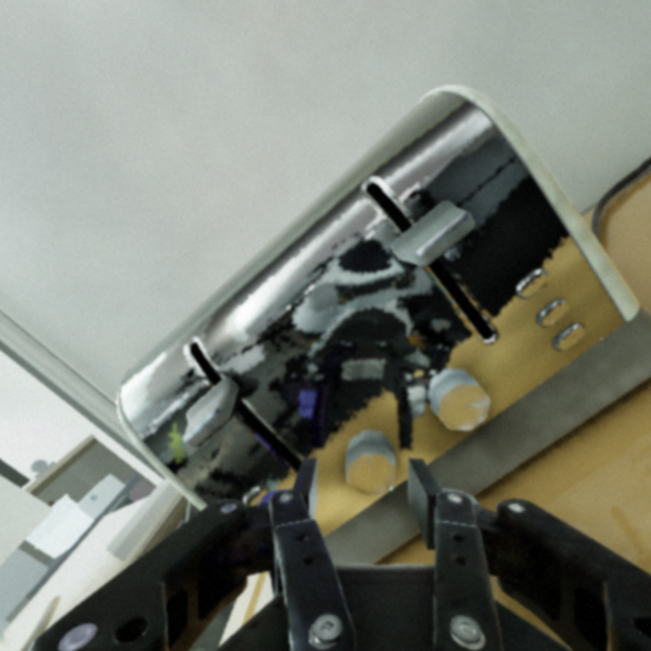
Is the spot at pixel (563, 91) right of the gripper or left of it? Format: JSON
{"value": "right"}
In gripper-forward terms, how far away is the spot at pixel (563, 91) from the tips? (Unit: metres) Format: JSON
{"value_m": 0.199}
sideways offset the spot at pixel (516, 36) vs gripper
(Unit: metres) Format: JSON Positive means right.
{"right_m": 0.165}
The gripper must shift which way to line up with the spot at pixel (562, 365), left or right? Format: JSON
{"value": "right"}
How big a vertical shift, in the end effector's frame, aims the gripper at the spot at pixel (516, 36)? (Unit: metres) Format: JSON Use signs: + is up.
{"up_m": 0.368}
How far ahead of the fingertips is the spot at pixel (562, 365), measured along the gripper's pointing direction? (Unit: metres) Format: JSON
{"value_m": 0.007}
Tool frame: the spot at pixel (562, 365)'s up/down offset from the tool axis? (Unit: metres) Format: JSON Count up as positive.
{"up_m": 0.054}
